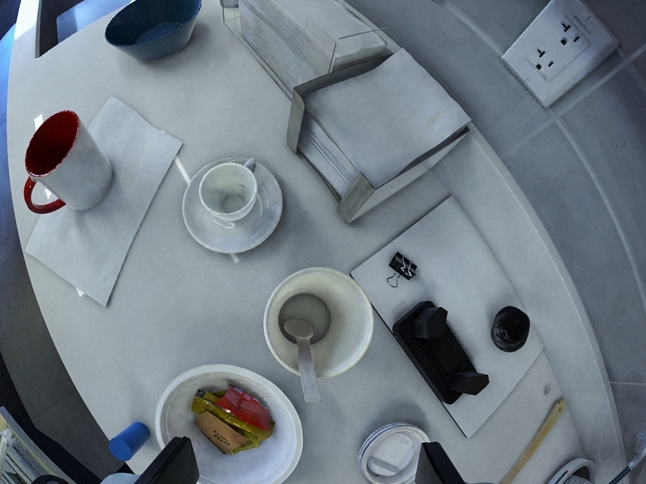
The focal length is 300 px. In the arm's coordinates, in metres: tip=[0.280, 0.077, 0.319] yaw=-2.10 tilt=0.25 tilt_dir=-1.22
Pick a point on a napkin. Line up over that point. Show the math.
Napkin: at (348, 111)
Where the gripper would land: (284, 363)
Gap right in the image ≈ 0.058 m
Gap up in the image ≈ 0.269 m
Image right, in the arm's axes = (cos(yaw), sin(yaw)) = (cos(-2.10), sin(-2.10)) = (-0.505, -0.863)
Image up, in the arm's axes = (-sin(yaw), cos(yaw)) = (0.863, -0.505)
Move = gap right × image right + gap up × image up = 0.058 × (-0.505, -0.863) + 0.269 × (0.863, -0.505) = (0.203, -0.186) m
Target = tip + move = (0.280, 0.077) + (0.203, -0.186) = (0.483, -0.109) m
Distance to move = √(0.203² + (-0.186)²) = 0.275 m
Lined up to begin with (within 0.02 m)? 0.275 ≥ 0.02, so no
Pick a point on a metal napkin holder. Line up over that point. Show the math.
Metal napkin holder: at (358, 196)
Where the gripper would land: (284, 363)
Gap right in the image ≈ 0.070 m
Gap up in the image ≈ 0.175 m
Image right, in the arm's axes = (cos(yaw), sin(yaw)) = (cos(-2.10), sin(-2.10)) = (-0.505, -0.863)
Image up, in the arm's axes = (-sin(yaw), cos(yaw)) = (0.863, -0.505)
Move = gap right × image right + gap up × image up = 0.070 × (-0.505, -0.863) + 0.175 × (0.863, -0.505) = (0.116, -0.149) m
Target = tip + move = (0.280, 0.077) + (0.116, -0.149) = (0.396, -0.072) m
Distance to move = √(0.116² + (-0.149)²) = 0.189 m
Lined up to begin with (within 0.02 m)? 0.189 ≥ 0.02, so no
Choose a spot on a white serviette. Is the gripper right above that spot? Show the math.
White serviette: at (103, 228)
Where the gripper would land: (284, 363)
Gap right in the image ≈ -0.243 m
Gap up in the image ≈ 0.151 m
Image right, in the arm's axes = (cos(yaw), sin(yaw)) = (cos(-2.10), sin(-2.10)) = (-0.505, -0.863)
Image up, in the arm's axes = (-sin(yaw), cos(yaw)) = (0.863, -0.505)
Move = gap right × image right + gap up × image up = -0.243 × (-0.505, -0.863) + 0.151 × (0.863, -0.505) = (0.253, 0.133) m
Target = tip + move = (0.280, 0.077) + (0.253, 0.133) = (0.533, 0.210) m
Distance to move = √(0.253² + 0.133²) = 0.286 m
Lined up (within 0.02 m)? 0.286 ≥ 0.02, so no
